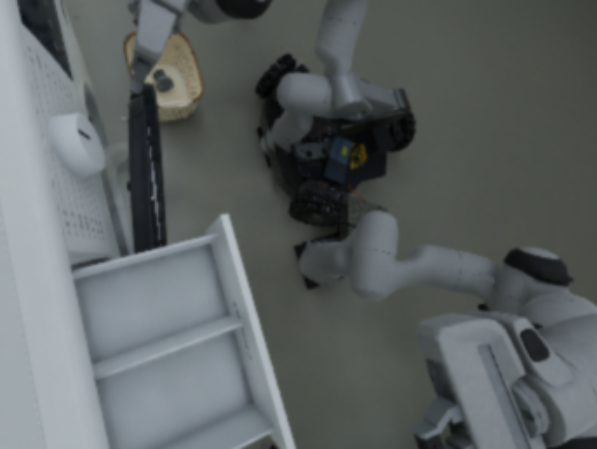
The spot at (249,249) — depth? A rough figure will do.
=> Approximately 112 centimetres
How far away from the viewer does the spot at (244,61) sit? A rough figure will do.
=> Approximately 127 centimetres
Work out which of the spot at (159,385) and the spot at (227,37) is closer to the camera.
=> The spot at (159,385)
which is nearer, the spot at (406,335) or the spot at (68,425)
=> The spot at (68,425)
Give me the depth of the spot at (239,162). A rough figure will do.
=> Approximately 117 centimetres
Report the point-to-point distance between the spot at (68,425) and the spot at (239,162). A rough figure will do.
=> Approximately 107 centimetres
